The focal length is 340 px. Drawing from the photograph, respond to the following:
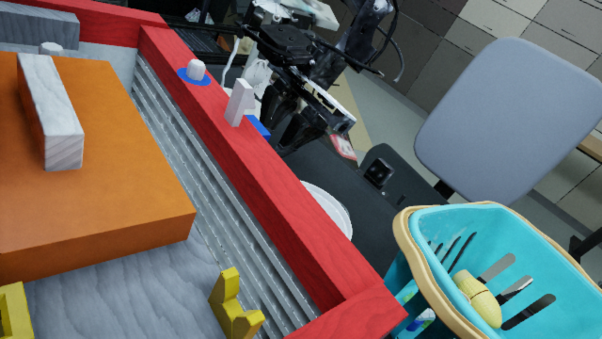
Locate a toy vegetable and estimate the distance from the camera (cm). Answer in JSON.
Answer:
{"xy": [473, 288], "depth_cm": 45.6}

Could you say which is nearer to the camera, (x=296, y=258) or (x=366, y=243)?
(x=296, y=258)

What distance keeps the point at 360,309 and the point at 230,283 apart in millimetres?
63

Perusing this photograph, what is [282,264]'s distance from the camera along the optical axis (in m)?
0.193

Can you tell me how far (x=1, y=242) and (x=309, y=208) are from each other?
13.6cm

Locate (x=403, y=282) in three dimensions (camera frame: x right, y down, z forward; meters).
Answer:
(0.108, 0.119, 0.361)

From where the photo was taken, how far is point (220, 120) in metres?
0.233

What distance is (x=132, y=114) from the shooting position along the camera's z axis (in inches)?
6.67

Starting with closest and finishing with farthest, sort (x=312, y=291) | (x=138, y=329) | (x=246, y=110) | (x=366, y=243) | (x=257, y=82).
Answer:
(x=138, y=329) → (x=312, y=291) → (x=366, y=243) → (x=257, y=82) → (x=246, y=110)

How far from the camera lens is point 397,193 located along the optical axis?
105.8cm

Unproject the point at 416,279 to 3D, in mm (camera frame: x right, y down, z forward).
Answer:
(102, 97, 304)

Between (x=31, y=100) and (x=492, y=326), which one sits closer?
(x=31, y=100)

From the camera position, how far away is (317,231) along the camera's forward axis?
0.616 feet

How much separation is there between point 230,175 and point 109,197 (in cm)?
9.6

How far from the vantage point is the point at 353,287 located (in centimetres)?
16.7

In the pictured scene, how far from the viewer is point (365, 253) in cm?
48.2

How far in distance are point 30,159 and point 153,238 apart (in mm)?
52

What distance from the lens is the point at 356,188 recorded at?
1.981 ft
